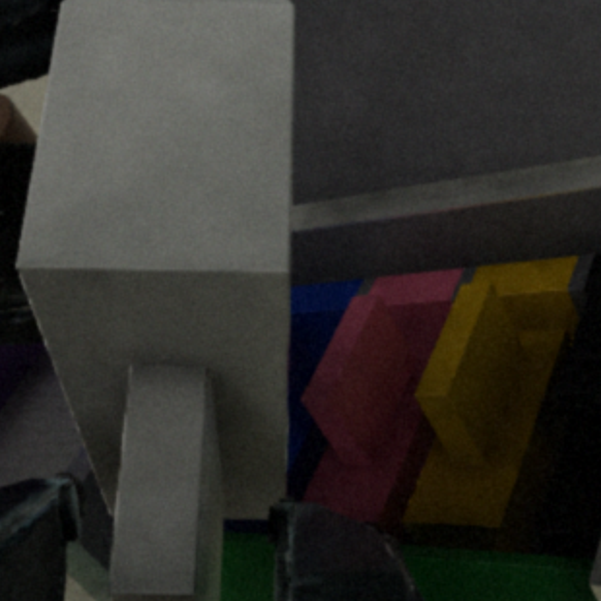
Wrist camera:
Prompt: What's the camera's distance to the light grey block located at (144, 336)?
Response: about 7.5 centimetres

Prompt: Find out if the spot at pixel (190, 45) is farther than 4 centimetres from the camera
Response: yes

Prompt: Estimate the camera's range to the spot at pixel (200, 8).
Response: about 8.1 centimetres

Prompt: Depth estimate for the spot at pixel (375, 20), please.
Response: about 18.9 centimetres

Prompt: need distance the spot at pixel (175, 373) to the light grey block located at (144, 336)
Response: about 0.4 centimetres

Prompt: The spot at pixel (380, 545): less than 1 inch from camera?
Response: no

